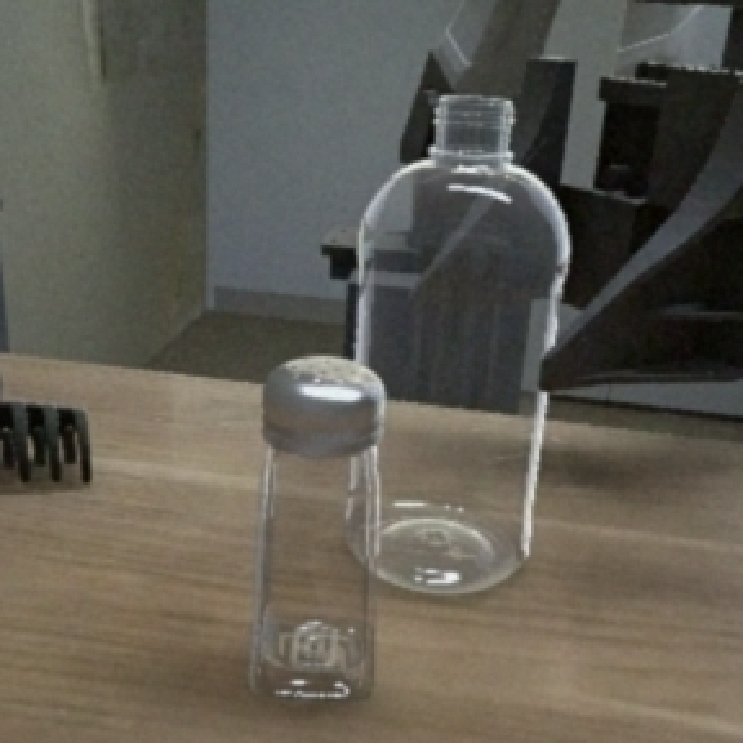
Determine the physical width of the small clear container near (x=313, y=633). 34 millimeters.
